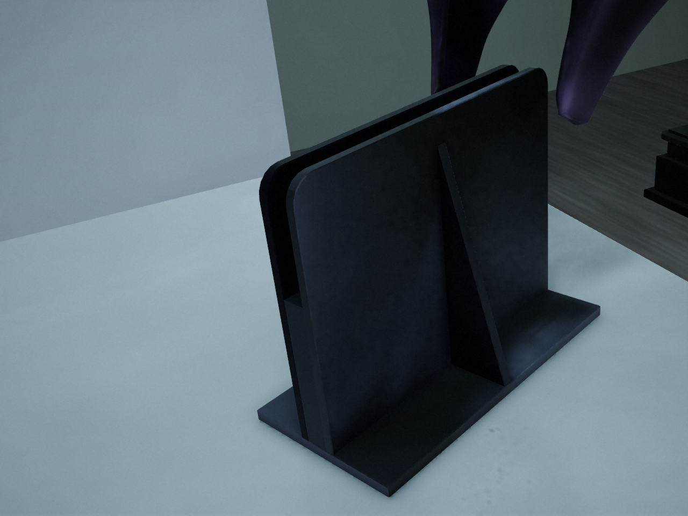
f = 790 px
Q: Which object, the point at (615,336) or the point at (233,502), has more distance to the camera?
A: the point at (615,336)
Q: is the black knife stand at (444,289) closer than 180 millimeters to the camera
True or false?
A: false
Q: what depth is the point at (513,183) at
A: roughly 363 millimeters
